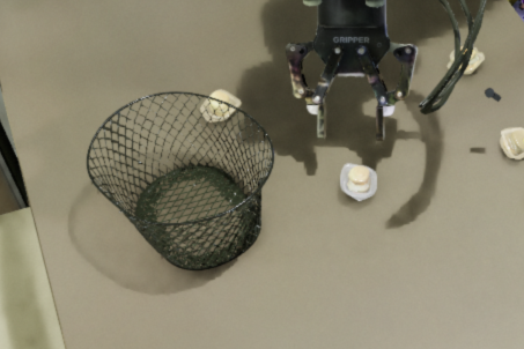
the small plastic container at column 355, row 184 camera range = 1.21 metres
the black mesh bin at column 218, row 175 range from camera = 1.26 metres
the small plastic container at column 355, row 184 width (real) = 0.04 metres
